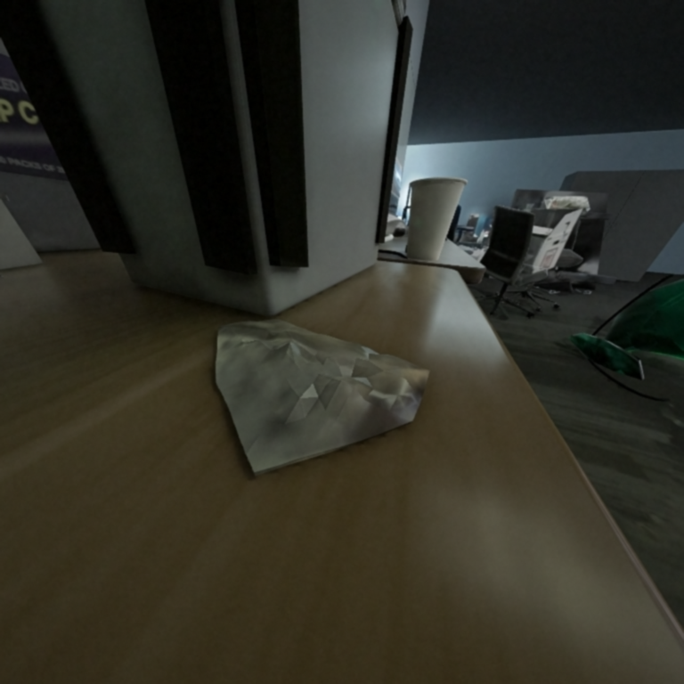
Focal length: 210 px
[INFO] viewer distance to the white paper cup at (436, 213): 32 centimeters.
[INFO] the surface at (195, 168) ↔ the white paper cup at (436, 213) distance: 34 centimeters.
[INFO] sensor-to-surface at (673, 584) distance: 53 centimeters.
[INFO] the surface at (459, 412) depth: 6 centimeters.
[INFO] closer to viewer the surface at (25, 370) vs the surface at (399, 225): The surface at (25, 370).
[INFO] the surface at (453, 358) observed depth: 9 centimeters.
[INFO] dist the surface at (25, 370) to the surface at (673, 584): 124 centimeters.
